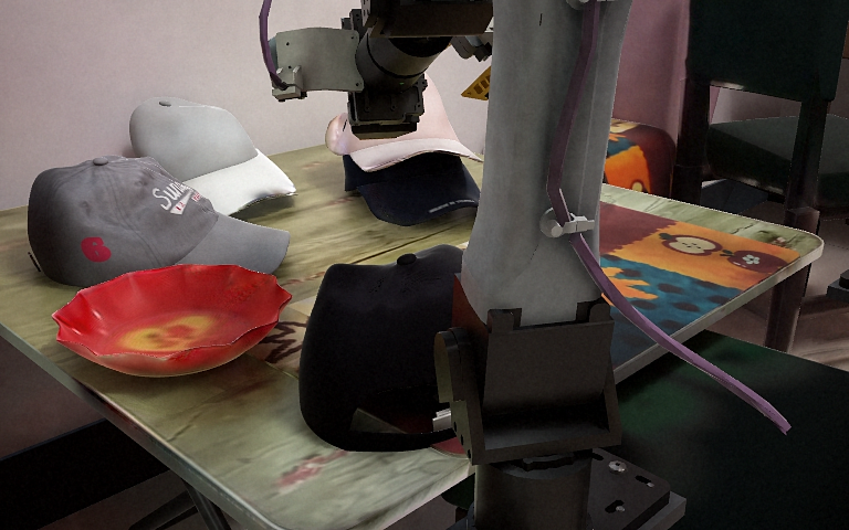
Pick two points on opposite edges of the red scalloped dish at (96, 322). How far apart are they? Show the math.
Physical span ≈ 19.3 cm
Opposite edges: (56, 339), (288, 302)
Apparent span = √((288 - 56)² + (339 - 302)²) = 235 px
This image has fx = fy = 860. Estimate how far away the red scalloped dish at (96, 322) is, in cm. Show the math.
Distance from the camera = focal length · physical span / apparent span = 860 · 19.3 / 235 = 70.6 cm
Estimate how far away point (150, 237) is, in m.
0.875
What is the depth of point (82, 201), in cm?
85.6
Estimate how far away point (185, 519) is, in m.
1.298
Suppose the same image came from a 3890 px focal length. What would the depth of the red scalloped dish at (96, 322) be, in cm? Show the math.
Distance from the camera = focal length · physical span / apparent span = 3890 · 19.3 / 235 = 319.5 cm
